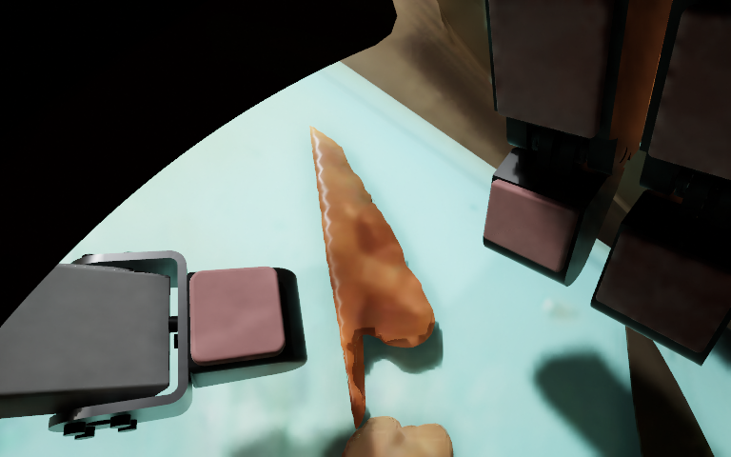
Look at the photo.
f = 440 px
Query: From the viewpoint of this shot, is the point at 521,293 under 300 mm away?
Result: Yes.
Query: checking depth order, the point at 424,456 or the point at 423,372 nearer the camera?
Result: point at 424,456
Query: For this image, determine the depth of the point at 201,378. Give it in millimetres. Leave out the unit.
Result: 100
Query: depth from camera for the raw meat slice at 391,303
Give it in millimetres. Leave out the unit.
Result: 154
